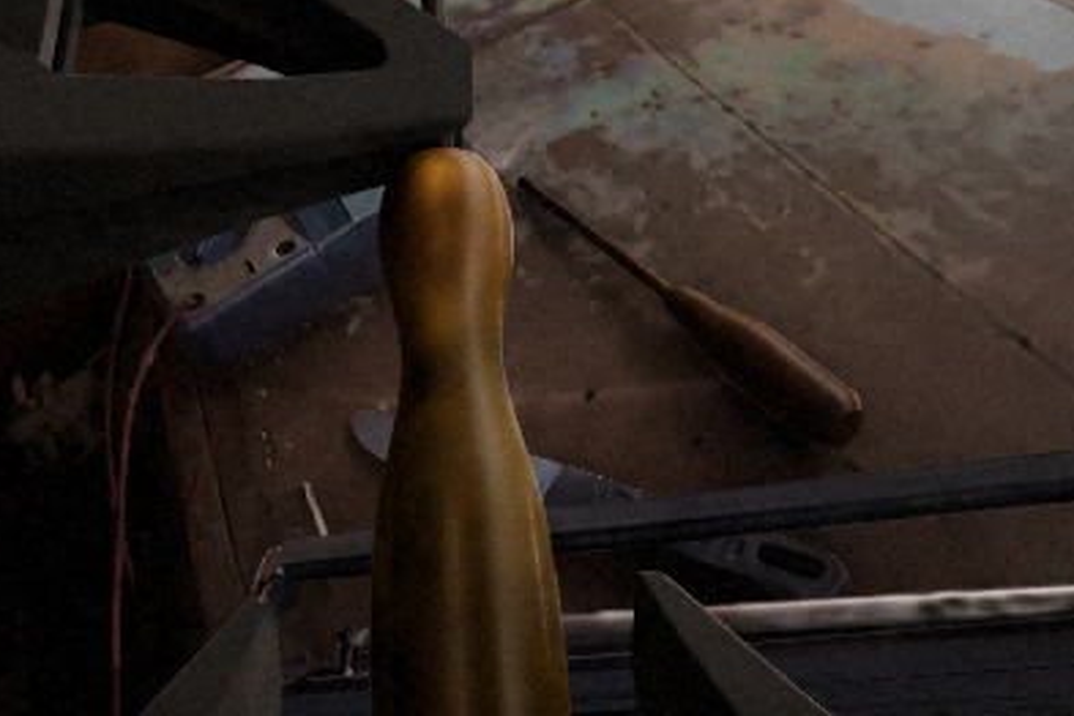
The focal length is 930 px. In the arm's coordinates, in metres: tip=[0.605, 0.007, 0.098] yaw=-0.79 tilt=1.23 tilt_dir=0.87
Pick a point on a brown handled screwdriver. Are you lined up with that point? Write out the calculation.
Brown handled screwdriver: at (722, 337)
Where the gripper would land if lowered straight down: (503, 708)
Gap right in the image ≈ 0.059 m
Gap up in the image ≈ 0.157 m
Image right, in the arm's axes = (cos(yaw), sin(yaw)) = (cos(-0.79), sin(-0.79)) = (0.704, -0.710)
Image up, in the arm's axes = (-sin(yaw), cos(yaw)) = (0.710, 0.704)
Move = gap right · image right + gap up · image up = 0.059 · (0.704, -0.710) + 0.157 · (0.710, 0.704) = (0.153, 0.069) m
New position = tip + move = (0.605, 0.007) + (0.153, 0.069) = (0.758, 0.076) m
Length of the move = √(0.153² + 0.069²) = 0.168 m
Lined up (within 0.02 m)? 0.168 ≥ 0.02, so no
